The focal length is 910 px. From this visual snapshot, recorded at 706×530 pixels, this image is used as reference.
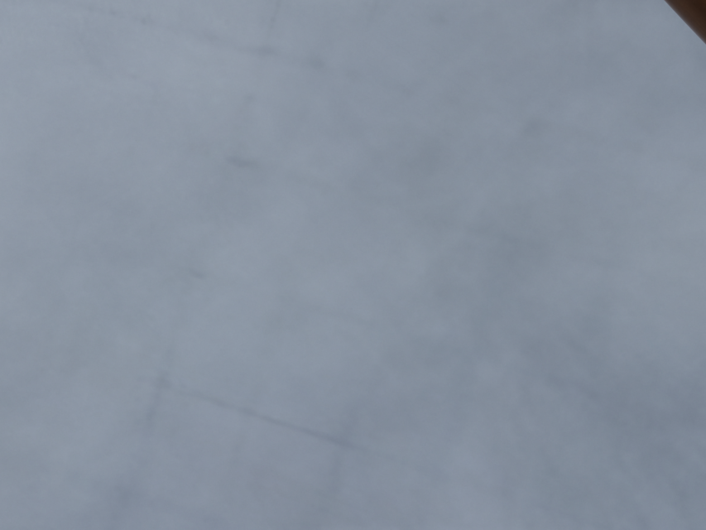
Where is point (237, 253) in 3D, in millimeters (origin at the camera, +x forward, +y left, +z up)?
(183, 23, 2)

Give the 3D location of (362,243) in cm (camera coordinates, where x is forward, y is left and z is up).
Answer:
(18.0, -0.2, 0.4)

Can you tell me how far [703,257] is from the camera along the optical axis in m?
0.172

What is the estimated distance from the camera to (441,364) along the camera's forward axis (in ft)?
0.577

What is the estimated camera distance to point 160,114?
0.613 ft

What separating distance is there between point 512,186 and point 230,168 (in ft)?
0.186

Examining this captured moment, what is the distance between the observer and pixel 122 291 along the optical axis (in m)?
0.185

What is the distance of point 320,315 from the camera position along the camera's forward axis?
180 mm

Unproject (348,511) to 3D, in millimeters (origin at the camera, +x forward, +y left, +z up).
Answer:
(176, 1, -48)

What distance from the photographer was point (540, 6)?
180 millimetres

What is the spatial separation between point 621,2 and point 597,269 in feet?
0.172

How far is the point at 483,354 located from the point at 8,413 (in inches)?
3.83

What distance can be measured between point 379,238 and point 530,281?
3.0 cm

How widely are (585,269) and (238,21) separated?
0.086 m

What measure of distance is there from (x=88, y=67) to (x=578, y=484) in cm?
12.9

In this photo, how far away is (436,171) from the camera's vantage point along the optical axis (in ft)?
0.588

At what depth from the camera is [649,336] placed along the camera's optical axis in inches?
6.77

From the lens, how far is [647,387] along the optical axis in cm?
17.1
